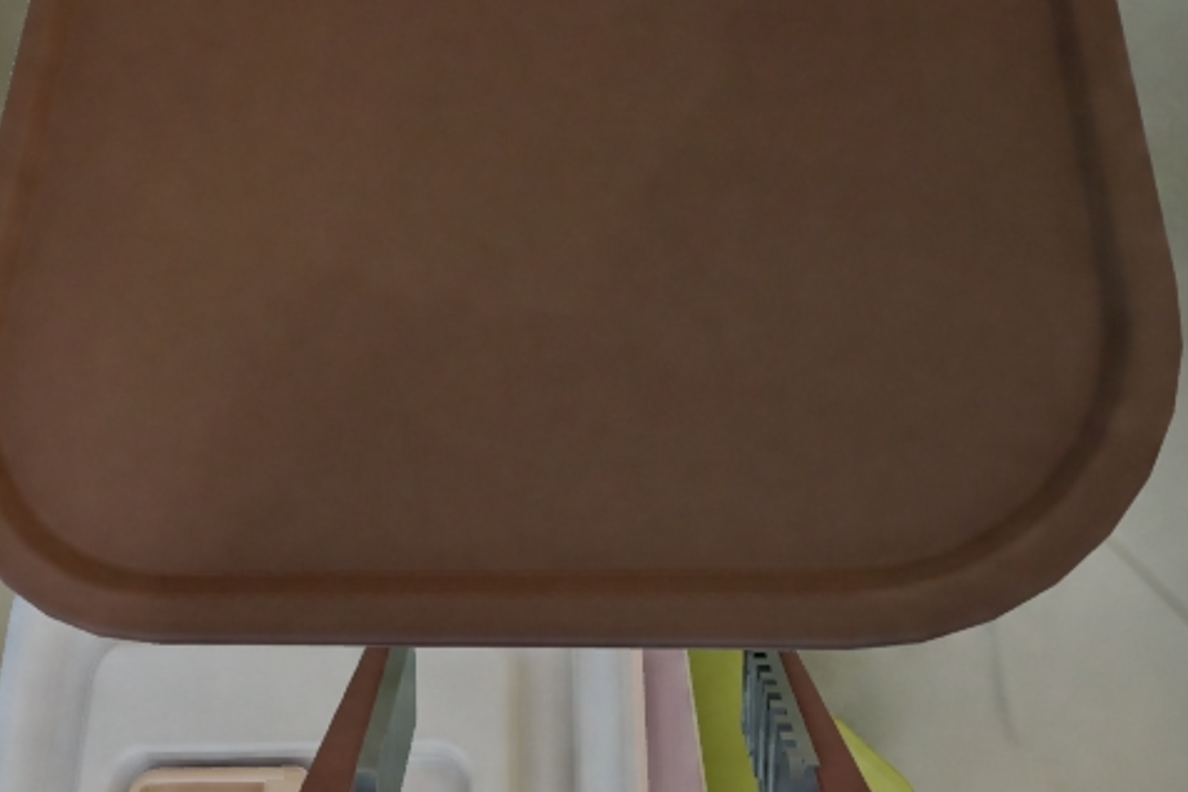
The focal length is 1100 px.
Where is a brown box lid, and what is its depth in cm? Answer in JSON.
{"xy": [653, 43], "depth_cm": 16.5}
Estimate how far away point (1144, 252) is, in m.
0.137
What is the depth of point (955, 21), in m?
0.156
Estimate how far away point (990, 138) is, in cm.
14.9
